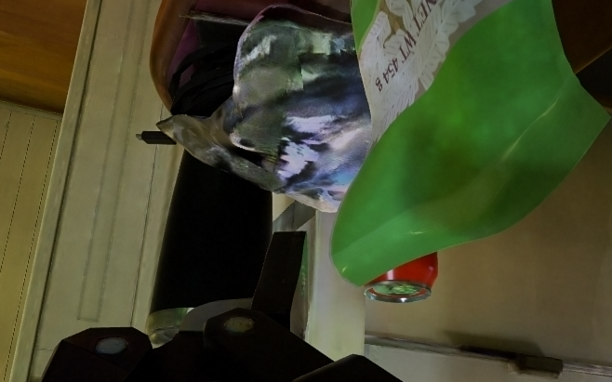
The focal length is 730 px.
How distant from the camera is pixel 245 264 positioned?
20.91 inches

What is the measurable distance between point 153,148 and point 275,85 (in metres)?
1.410

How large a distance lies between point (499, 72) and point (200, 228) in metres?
0.395

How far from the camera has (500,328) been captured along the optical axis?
2006 millimetres

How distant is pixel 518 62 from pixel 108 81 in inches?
68.86

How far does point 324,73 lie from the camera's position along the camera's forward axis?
0.428 meters

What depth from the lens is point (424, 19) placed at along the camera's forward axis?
197 millimetres

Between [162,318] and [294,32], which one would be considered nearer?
[294,32]

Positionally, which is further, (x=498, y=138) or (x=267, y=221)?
(x=267, y=221)

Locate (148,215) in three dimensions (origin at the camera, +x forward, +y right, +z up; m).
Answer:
(1.720, -0.365, -0.056)

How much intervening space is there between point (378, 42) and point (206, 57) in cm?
28.4

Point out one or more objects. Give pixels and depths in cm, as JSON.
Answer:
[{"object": "food pouch", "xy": [453, 117], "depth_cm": 18.4}, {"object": "crumpled bag", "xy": [292, 97], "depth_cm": 42.8}]

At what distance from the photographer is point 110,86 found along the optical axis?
1804mm

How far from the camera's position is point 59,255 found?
1.612 meters

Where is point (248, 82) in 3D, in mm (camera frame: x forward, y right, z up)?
(421, -33, 62)

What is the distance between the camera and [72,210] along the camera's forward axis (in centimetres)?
165.8

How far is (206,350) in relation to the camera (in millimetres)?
111

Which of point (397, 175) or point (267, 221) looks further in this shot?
point (267, 221)
